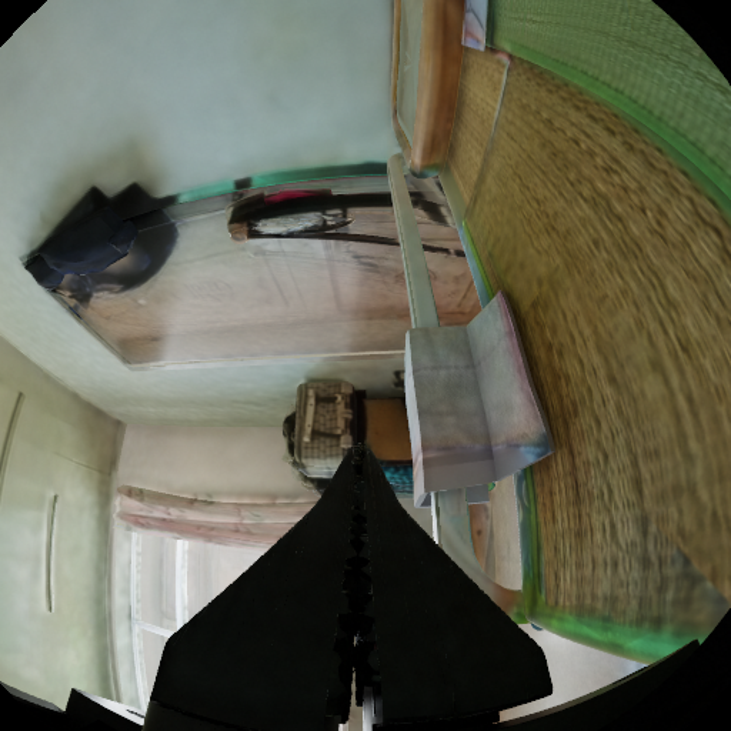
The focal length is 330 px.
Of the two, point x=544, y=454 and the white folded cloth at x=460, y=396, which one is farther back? The white folded cloth at x=460, y=396
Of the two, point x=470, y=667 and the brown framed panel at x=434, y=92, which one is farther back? The brown framed panel at x=434, y=92
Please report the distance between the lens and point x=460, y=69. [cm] 28.9 centimeters
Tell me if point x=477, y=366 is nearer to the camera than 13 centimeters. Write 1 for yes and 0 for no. 0
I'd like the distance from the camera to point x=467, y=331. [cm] 32.2 centimeters
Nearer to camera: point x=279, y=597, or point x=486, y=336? Point x=279, y=597
